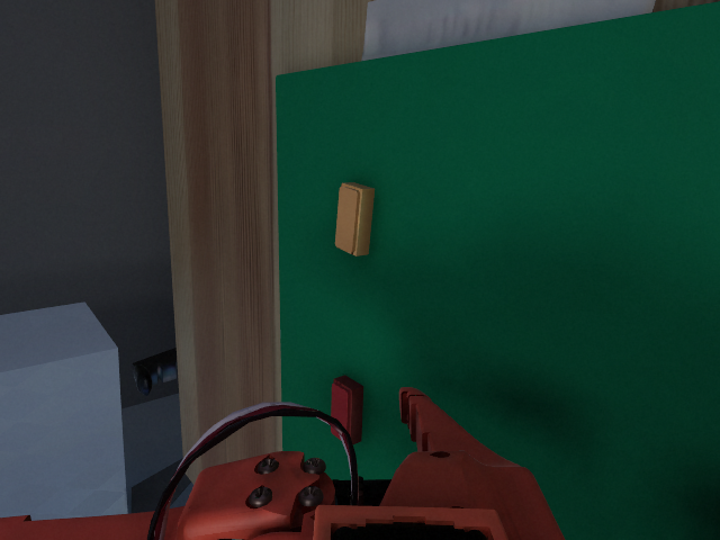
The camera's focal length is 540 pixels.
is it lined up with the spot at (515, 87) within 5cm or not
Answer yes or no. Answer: No.
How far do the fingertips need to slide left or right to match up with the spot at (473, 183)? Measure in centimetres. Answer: Right by 4.4cm.
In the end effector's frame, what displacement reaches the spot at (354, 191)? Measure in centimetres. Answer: Left by 0.1cm, up by 6.6cm and forward by 6.7cm.
